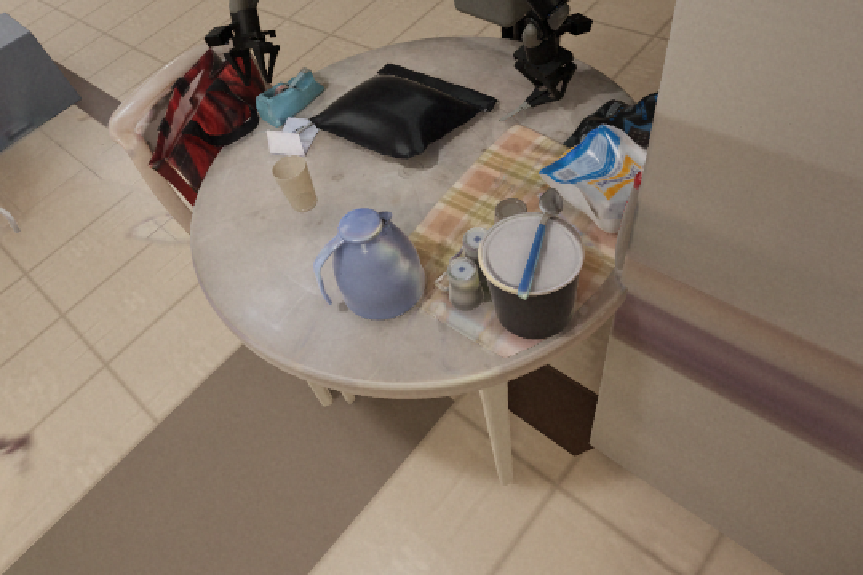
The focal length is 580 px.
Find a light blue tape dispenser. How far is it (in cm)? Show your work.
Pixel: (298, 91)
Opposite edges: (260, 117), (314, 78)
Apparent size = sqrt((314 - 260)^2 + (117 - 78)^2) = 67 px
Actual size ≈ 15.6 cm
Depth = focal length * actual size / apparent size = 580 * 15.6 / 67 = 135.0 cm
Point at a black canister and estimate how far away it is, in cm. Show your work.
Pixel: (548, 307)
Opposite edges: (494, 309), (575, 306)
Apparent size = sqrt((575 - 494)^2 + (309 - 306)^2) = 81 px
Actual size ≈ 11.9 cm
Depth = focal length * actual size / apparent size = 580 * 11.9 / 81 = 85.2 cm
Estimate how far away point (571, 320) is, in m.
0.905
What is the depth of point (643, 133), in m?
1.052
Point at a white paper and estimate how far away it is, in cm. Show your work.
Pixel: (293, 147)
Opposite edges: (267, 134), (314, 137)
Apparent size = sqrt((314 - 267)^2 + (137 - 134)^2) = 47 px
Actual size ≈ 10.4 cm
Depth = focal length * actual size / apparent size = 580 * 10.4 / 47 = 128.3 cm
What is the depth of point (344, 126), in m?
1.234
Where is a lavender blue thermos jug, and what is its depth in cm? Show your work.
Pixel: (387, 270)
Opposite edges: (322, 295), (416, 252)
Apparent size = sqrt((416 - 322)^2 + (295 - 252)^2) = 103 px
Actual size ≈ 16.9 cm
Depth = focal length * actual size / apparent size = 580 * 16.9 / 103 = 95.2 cm
